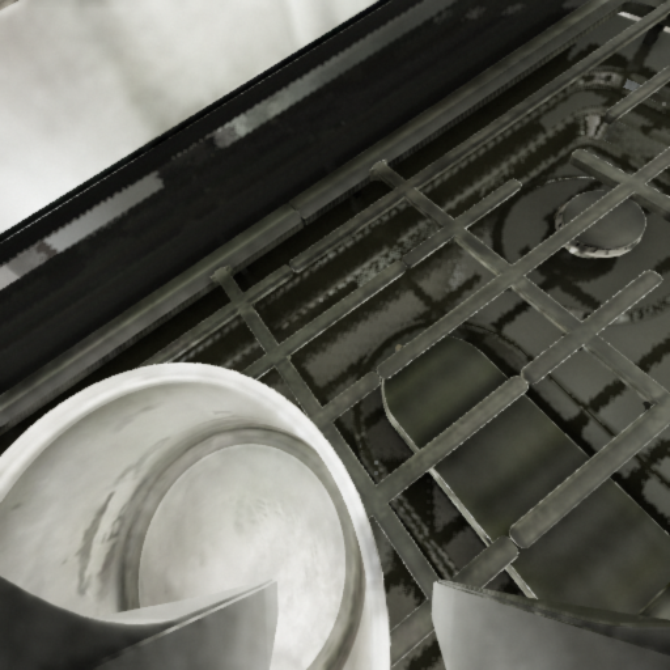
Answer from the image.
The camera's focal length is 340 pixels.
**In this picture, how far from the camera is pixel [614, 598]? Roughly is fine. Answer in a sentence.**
Pixel [614, 598] has a depth from the camera of 16 cm.

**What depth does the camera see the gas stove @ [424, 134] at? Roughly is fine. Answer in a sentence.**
Looking through the camera, the gas stove @ [424, 134] is about 27 cm away.

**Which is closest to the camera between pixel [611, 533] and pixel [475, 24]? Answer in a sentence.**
Between pixel [611, 533] and pixel [475, 24], the one that comes first in depth is pixel [611, 533].

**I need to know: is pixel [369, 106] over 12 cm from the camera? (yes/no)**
yes

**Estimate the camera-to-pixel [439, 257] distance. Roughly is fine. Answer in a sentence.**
In camera coordinates, pixel [439, 257] has a depth of 29 cm.

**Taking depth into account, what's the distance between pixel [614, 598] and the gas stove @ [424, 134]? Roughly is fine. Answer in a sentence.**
The estimated distance from the gas stove @ [424, 134] to pixel [614, 598] is 32 cm.

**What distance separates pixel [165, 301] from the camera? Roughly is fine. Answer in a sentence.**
The range from the camera to pixel [165, 301] is 25 cm.

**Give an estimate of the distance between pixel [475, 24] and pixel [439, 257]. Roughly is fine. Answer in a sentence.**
From pixel [475, 24] to pixel [439, 257] it is 19 cm.

